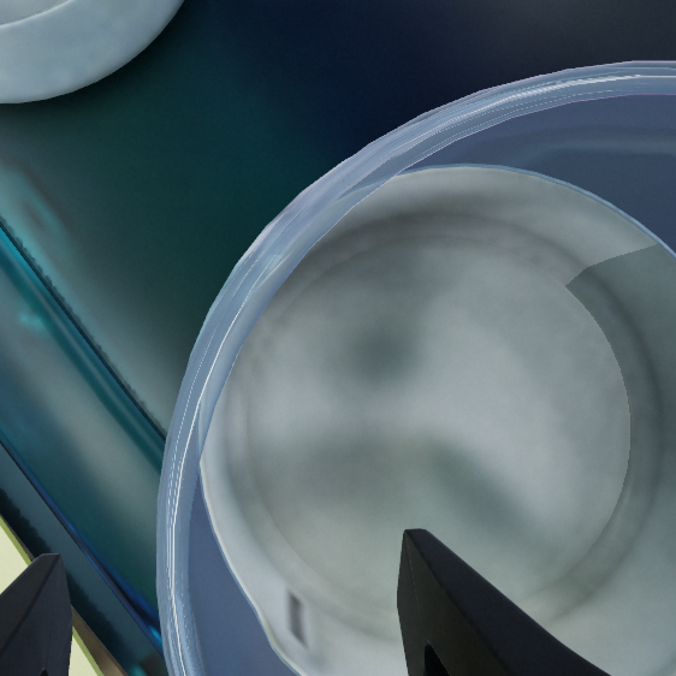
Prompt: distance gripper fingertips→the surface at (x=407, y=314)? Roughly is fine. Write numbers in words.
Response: Nineteen centimetres

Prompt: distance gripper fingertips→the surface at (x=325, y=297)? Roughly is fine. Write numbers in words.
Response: Nineteen centimetres

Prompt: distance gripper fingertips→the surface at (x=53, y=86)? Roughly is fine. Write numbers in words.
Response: Twenty-two centimetres

